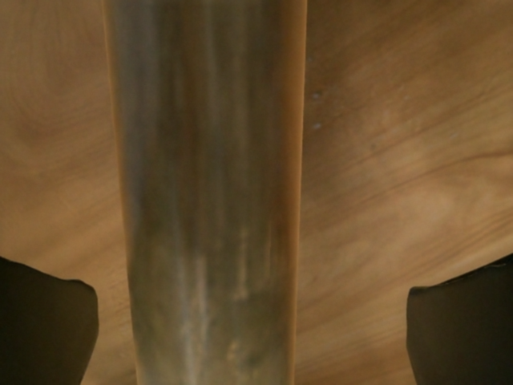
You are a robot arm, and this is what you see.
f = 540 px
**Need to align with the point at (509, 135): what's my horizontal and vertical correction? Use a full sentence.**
For a straight-on approach to the point at (509, 135), shift the end effector 2.5 inches right and 0.5 inches up.

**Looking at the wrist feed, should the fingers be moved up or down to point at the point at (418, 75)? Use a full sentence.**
Seen from the hand camera, aiming at the point at (418, 75) calls for a shift up.

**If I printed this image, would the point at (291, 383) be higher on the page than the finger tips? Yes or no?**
No.

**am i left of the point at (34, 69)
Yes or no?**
No.

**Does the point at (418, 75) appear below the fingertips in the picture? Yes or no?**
No.

